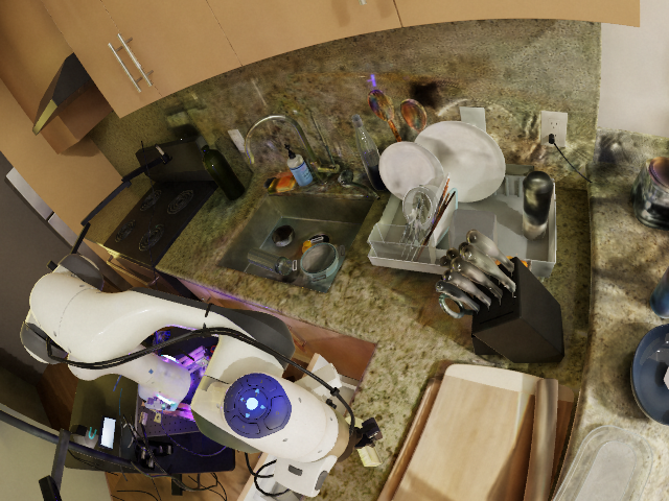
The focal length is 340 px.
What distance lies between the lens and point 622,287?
517mm

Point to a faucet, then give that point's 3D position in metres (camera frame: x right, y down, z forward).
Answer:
(316,164), at (-0.068, -0.320, 1.226)

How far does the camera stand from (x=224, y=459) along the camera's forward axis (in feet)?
2.705

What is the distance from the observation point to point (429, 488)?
50.7 cm

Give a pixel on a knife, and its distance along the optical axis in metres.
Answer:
(458, 266), 0.501 metres

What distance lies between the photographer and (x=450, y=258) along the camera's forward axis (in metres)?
0.553

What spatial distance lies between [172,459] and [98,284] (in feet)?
2.351

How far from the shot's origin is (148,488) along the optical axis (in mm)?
1509

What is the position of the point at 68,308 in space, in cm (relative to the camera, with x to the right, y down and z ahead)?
(-36.3, 7.9, 35.7)

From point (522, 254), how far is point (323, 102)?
0.774 metres

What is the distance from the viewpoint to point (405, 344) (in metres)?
0.763

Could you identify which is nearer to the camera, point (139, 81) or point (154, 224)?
point (139, 81)

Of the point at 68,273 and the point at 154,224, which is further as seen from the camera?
the point at 154,224

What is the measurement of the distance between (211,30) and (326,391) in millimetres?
776

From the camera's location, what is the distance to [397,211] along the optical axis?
1.018 metres

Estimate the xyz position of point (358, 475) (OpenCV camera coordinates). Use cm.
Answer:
(4.9, 47.2, 59.9)

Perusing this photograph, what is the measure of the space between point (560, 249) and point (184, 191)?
174.7 cm

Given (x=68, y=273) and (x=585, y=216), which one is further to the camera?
(x=585, y=216)

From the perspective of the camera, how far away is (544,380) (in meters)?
0.519
